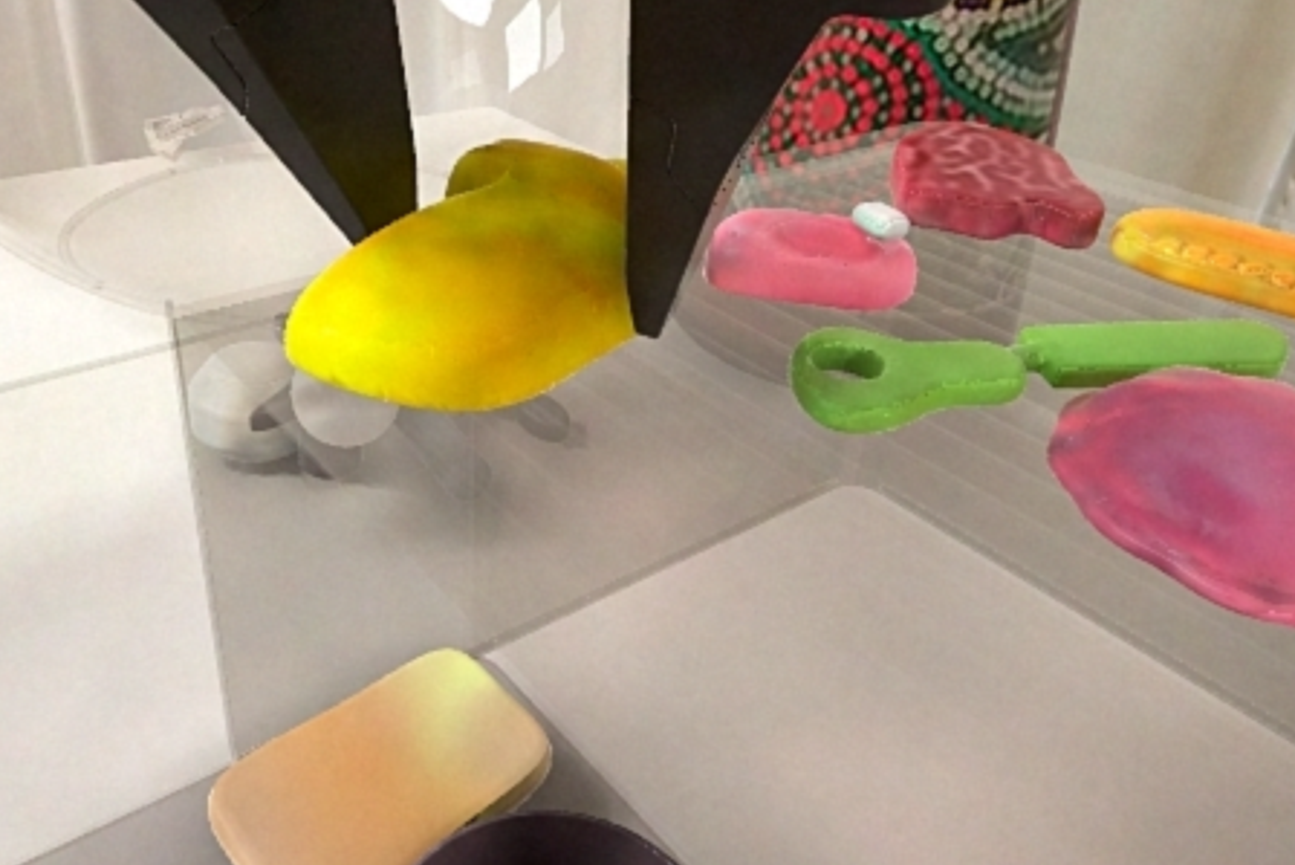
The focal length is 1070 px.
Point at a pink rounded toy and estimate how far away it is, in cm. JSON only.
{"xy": [842, 273], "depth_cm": 20.5}
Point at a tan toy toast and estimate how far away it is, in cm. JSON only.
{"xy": [487, 753], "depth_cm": 24.5}
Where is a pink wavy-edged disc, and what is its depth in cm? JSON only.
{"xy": [1166, 444], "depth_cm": 14.7}
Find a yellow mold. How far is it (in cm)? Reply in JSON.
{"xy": [524, 224], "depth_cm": 15.9}
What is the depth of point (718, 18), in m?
0.103
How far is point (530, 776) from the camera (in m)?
0.242
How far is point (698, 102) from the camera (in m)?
0.114
